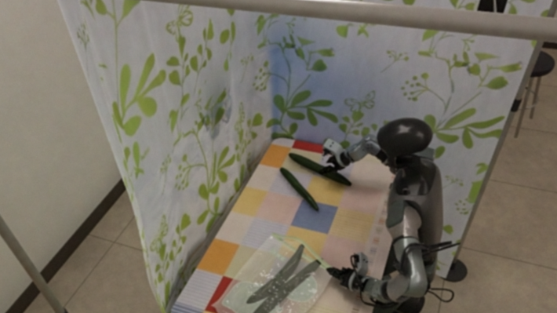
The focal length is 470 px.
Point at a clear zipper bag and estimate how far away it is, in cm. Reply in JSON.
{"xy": [287, 284], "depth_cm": 147.2}
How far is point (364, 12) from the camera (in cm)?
37.0
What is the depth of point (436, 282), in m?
2.39
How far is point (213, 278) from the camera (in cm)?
158.5
